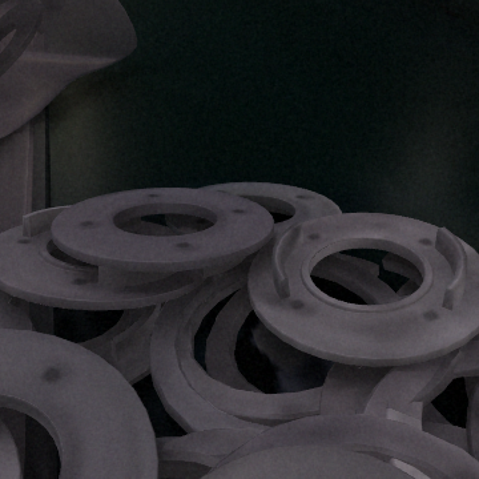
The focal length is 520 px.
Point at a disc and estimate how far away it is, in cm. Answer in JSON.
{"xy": [103, 214], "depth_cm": 11.0}
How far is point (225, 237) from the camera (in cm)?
10.0
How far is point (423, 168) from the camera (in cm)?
18.0
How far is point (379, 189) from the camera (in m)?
0.167
